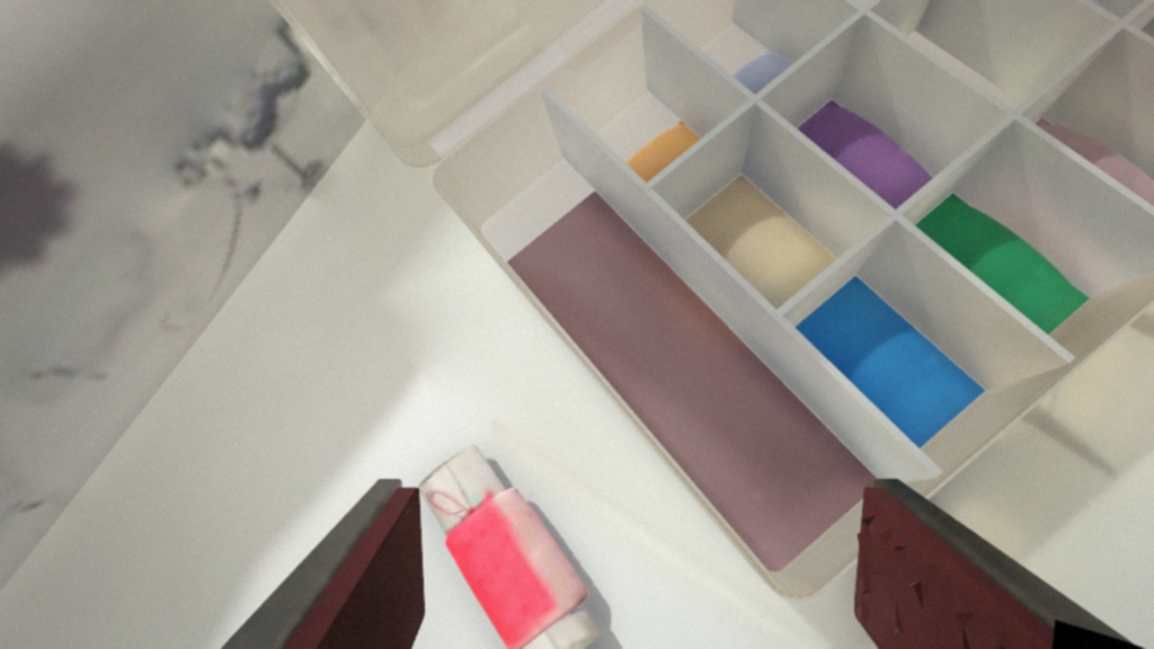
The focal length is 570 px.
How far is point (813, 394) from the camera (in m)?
0.127
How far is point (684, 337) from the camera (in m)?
0.134
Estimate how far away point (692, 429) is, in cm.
13.0
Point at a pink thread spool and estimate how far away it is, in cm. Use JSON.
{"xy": [507, 576], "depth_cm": 12.7}
